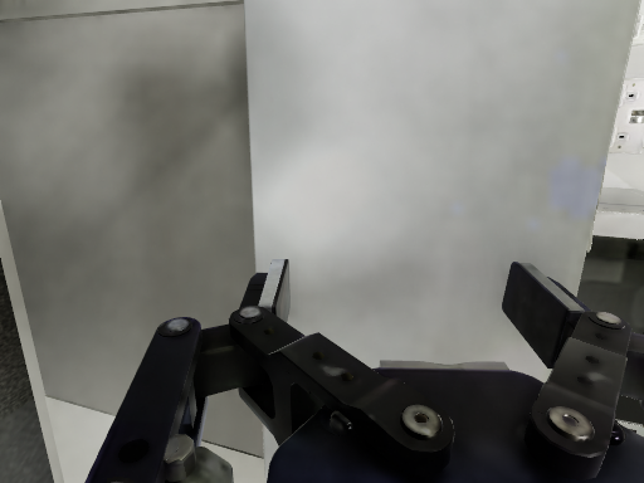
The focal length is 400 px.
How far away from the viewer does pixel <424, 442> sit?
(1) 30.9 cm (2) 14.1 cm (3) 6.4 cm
3
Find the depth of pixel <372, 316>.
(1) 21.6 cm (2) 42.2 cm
1
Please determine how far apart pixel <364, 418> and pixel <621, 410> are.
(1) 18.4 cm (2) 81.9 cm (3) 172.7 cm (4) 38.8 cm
2
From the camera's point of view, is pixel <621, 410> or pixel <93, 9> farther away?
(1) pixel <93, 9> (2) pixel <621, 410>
2
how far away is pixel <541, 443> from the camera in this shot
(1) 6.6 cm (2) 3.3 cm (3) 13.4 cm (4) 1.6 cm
1
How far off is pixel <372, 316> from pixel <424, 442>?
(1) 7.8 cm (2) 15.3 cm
2
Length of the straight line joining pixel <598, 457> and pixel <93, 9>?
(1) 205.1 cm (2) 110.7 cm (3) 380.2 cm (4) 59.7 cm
4
